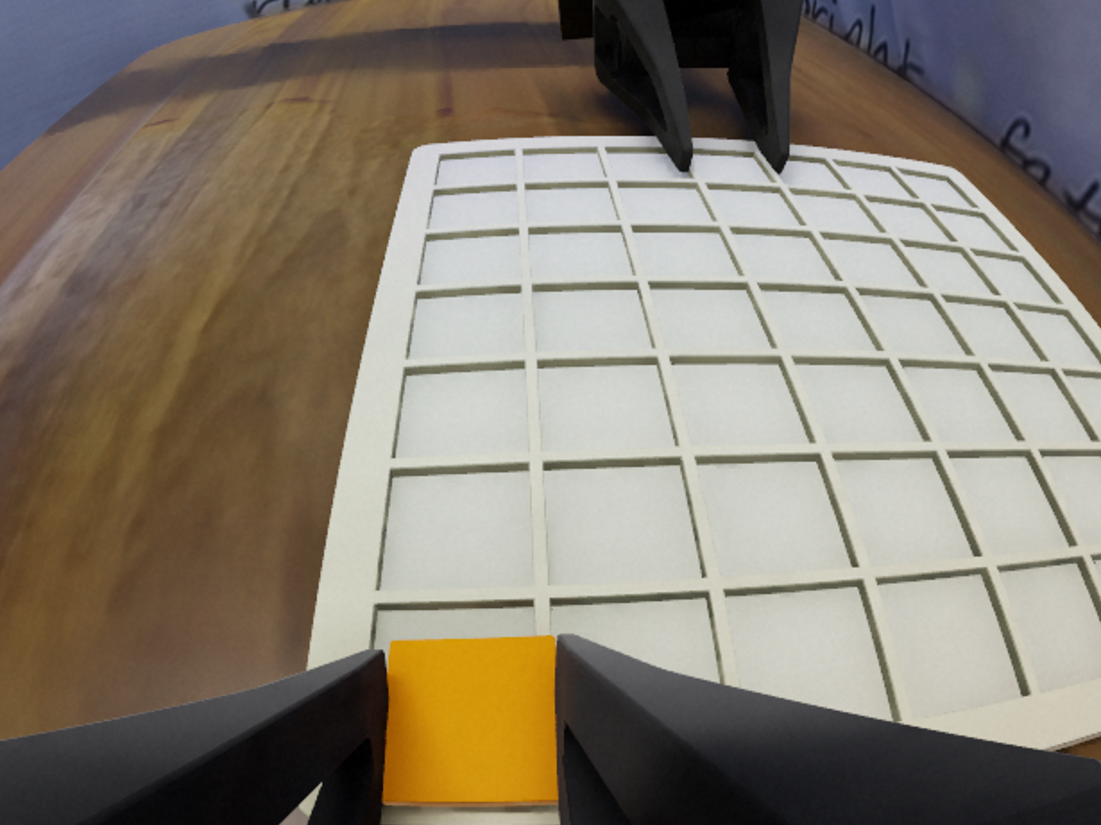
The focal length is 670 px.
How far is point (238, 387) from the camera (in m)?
0.156
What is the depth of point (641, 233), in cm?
18.1
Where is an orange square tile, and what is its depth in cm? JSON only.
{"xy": [453, 741], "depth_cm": 9.2}
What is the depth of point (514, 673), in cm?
9.8
